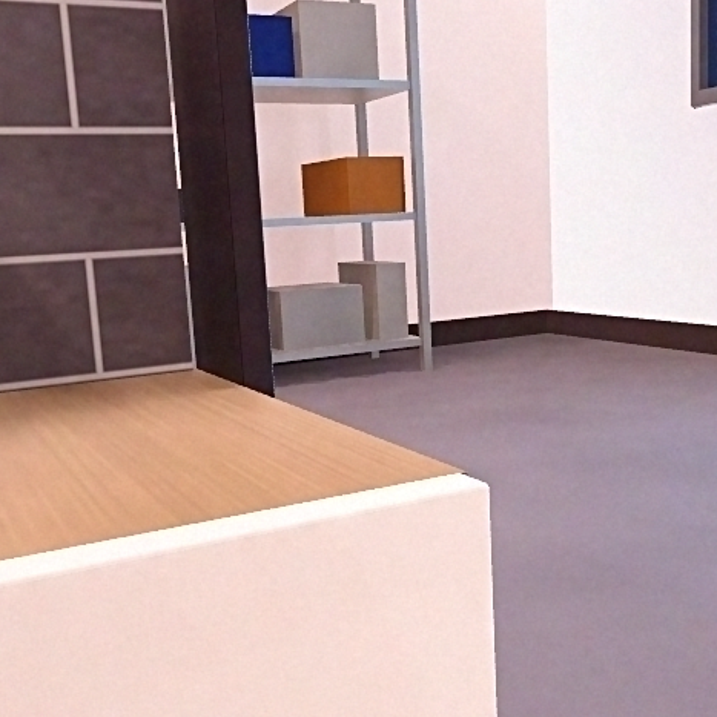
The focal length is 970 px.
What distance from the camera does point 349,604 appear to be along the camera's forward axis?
191 millimetres

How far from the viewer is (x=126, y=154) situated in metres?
0.38

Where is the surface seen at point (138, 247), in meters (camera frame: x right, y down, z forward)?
(-0.085, -0.043, 0.382)

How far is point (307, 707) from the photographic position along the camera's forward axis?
0.619ft

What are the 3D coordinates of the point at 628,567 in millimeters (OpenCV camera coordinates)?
(378, 292, 1329)

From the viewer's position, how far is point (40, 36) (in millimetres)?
359

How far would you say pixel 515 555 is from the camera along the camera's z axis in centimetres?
140.6

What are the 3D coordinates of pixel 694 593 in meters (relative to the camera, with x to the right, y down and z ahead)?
(0.434, 0.303, 1.224)

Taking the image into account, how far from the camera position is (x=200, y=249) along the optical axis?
377 millimetres

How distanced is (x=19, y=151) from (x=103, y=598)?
0.24 m

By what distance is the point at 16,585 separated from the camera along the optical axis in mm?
163

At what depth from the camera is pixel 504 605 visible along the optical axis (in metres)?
1.23

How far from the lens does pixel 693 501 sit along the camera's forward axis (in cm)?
160.8
